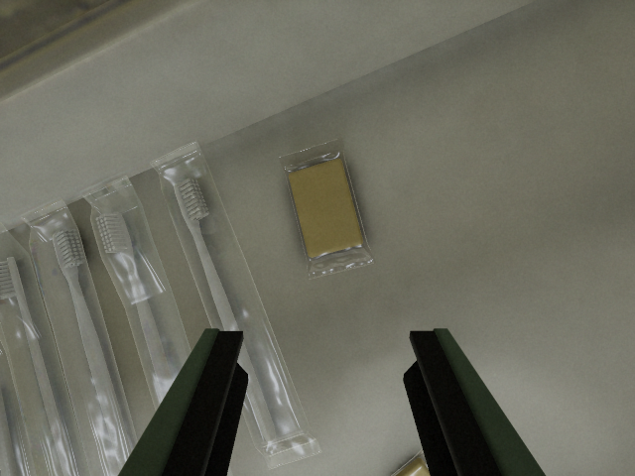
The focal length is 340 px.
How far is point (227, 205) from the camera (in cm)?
21.9
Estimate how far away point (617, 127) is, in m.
0.181
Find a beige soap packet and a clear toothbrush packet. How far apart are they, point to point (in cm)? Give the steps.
Beige soap packet: at (336, 222), depth ≈ 19.6 cm
Clear toothbrush packet: at (77, 315), depth ≈ 22.1 cm
Gap in the image plane ≈ 17.9 cm
Depth gap = 22.1 − 19.6 = 2.5 cm
Straight-line distance = √(gap in the image plane² + depth gap²) = √(17.9² + 2.5²) = 18.1 cm
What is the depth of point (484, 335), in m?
0.188
